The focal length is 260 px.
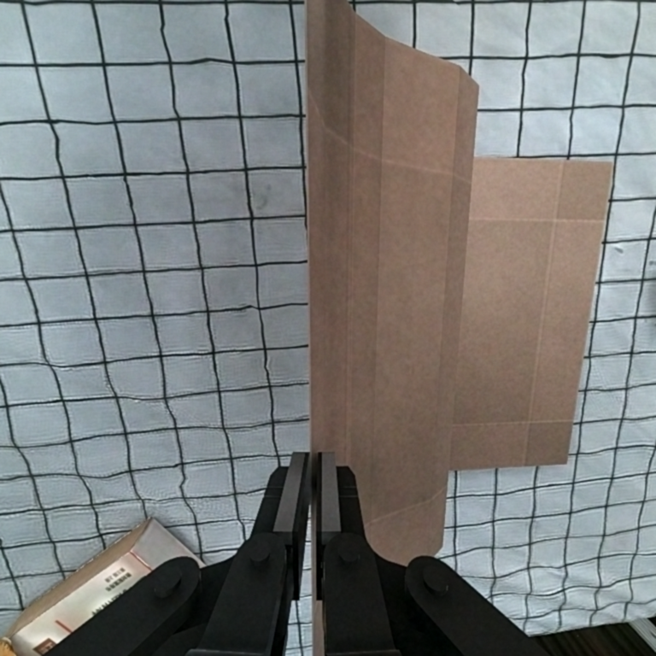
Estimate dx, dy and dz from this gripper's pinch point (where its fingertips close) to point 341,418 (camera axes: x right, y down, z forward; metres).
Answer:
(0.012, -0.015, 0.029)

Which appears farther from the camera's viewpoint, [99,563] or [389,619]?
[99,563]

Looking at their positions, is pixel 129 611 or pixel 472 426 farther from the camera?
pixel 472 426

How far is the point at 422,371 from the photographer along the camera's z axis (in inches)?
6.08

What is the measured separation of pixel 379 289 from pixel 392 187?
51 mm

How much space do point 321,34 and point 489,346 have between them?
0.846ft

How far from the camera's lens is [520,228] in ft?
0.79

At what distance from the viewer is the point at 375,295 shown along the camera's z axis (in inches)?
5.32

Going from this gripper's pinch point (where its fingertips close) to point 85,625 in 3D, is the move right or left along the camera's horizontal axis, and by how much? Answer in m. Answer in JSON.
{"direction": "left", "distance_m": 0.040}

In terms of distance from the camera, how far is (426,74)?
0.13 m

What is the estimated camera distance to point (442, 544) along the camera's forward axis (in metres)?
0.19

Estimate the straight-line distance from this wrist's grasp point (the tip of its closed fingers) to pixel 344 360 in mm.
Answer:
53

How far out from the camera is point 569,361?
265 millimetres

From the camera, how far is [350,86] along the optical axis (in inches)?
4.33

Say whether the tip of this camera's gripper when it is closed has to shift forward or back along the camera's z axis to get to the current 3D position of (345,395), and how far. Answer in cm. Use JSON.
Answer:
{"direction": "forward", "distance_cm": 3.0}

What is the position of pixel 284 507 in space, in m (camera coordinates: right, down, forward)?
(-0.013, 0.053, 0.077)

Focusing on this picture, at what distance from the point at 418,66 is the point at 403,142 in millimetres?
35

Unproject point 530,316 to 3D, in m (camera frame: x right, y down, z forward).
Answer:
(0.196, -0.011, 0.254)

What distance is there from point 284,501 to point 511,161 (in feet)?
1.00

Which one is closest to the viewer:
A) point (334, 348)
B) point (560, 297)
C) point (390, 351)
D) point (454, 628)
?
point (454, 628)

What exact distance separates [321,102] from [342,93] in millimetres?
19

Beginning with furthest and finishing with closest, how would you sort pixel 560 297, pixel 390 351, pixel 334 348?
pixel 560 297 > pixel 390 351 > pixel 334 348

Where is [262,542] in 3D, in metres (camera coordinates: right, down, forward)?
(-0.016, 0.052, 0.064)

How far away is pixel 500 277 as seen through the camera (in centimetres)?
24.5

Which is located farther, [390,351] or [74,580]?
[74,580]

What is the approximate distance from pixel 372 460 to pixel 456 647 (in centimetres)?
10.6

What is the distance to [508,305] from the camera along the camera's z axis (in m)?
0.25
